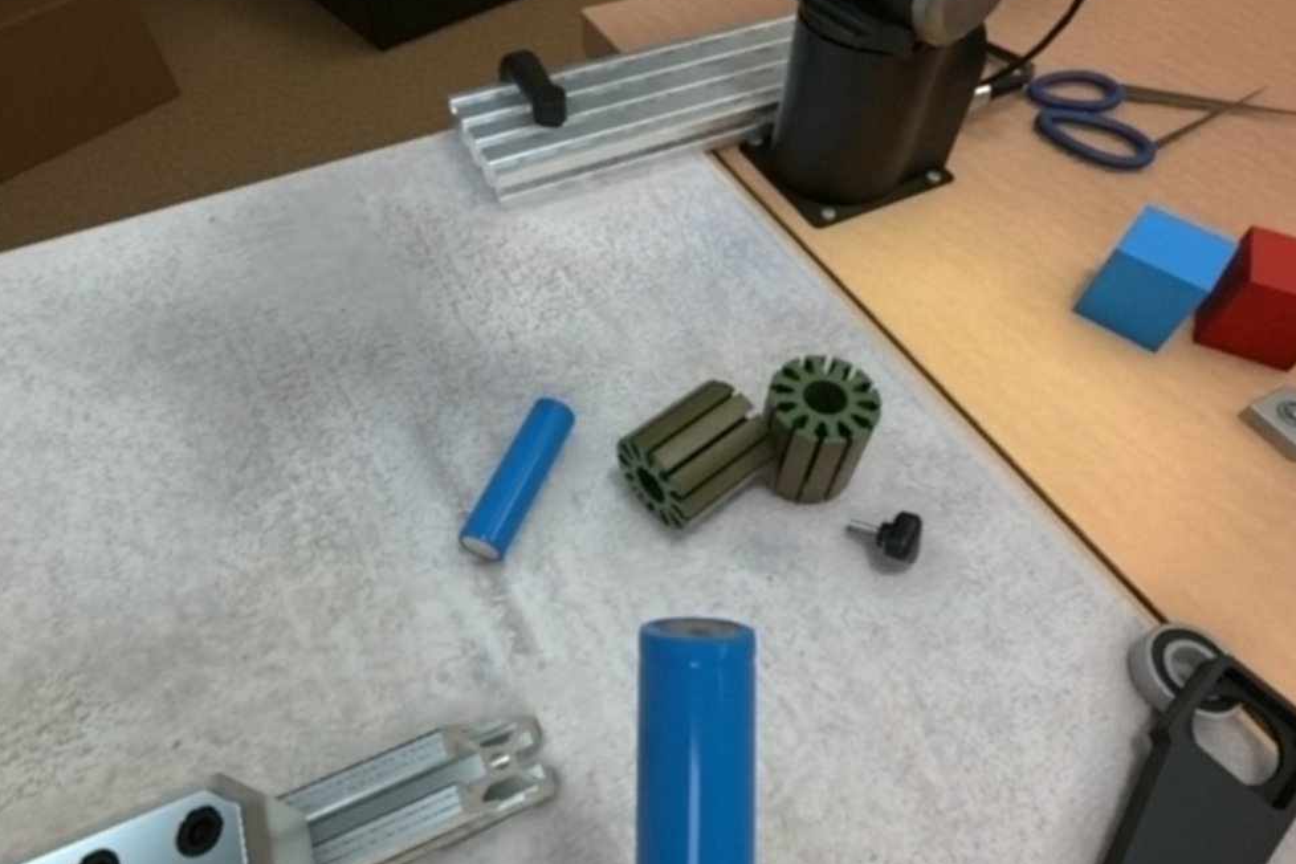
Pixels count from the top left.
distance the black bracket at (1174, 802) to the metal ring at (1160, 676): 4.2 centimetres
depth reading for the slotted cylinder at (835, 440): 26.1 centimetres
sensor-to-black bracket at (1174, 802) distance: 22.1 centimetres
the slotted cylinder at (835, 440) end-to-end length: 5.7 centimetres
